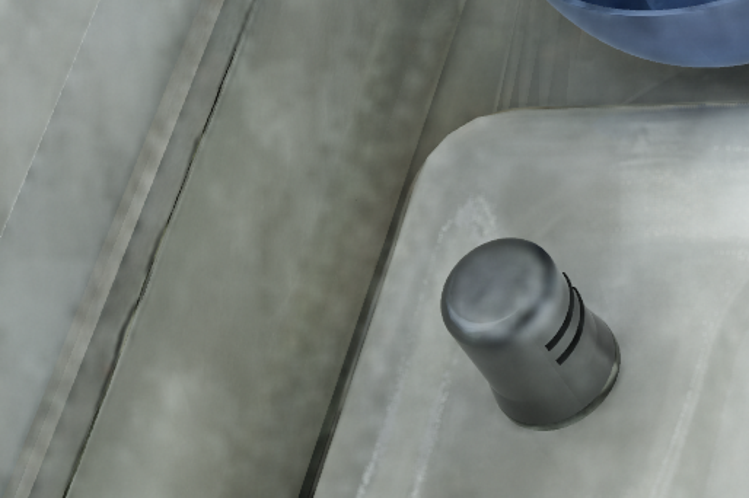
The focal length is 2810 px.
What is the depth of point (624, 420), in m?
0.920
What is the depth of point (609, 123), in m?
0.994
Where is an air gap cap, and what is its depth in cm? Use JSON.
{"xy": [506, 297], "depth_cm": 89.9}
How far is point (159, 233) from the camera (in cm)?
93.5
